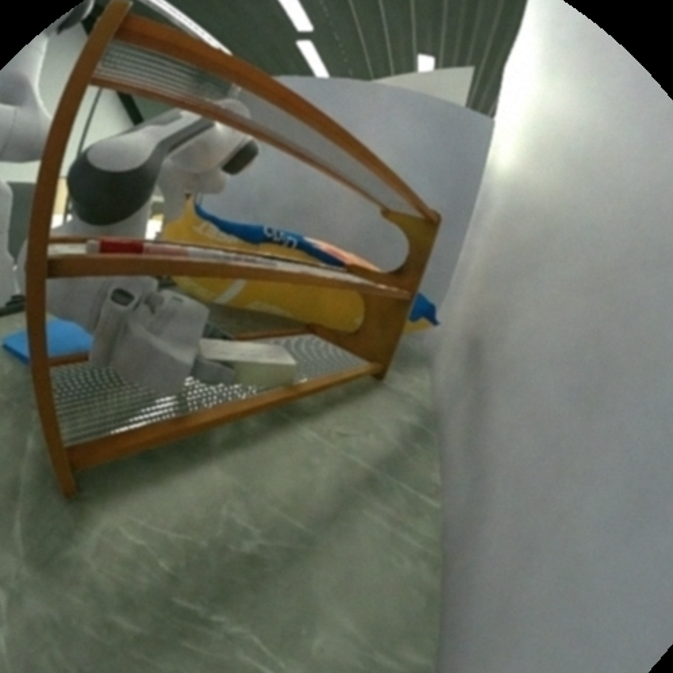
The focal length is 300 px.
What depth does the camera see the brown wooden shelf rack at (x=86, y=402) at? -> 202 mm
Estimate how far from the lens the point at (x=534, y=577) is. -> 93 mm
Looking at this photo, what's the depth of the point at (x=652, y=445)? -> 67 mm
